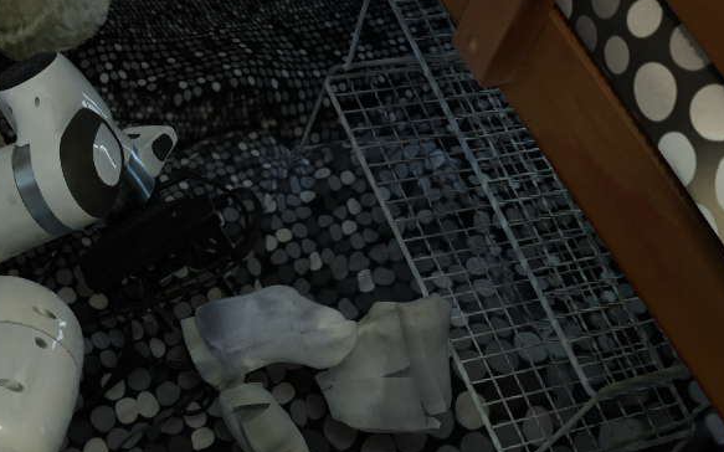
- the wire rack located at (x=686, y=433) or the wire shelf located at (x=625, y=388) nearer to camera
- The wire shelf, I think.
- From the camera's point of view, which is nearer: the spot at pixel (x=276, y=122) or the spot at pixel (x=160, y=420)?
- The spot at pixel (x=160, y=420) sits closer.
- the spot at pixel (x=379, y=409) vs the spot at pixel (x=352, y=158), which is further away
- That's the spot at pixel (x=352, y=158).
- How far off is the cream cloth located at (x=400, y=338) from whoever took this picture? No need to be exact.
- I'd estimate 5 ft.
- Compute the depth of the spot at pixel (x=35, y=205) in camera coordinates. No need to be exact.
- About 4 ft.
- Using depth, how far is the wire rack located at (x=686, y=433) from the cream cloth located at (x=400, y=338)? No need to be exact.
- Around 1 ft, point to point.
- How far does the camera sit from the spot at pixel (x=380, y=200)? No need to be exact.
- Roughly 5 ft from the viewpoint.
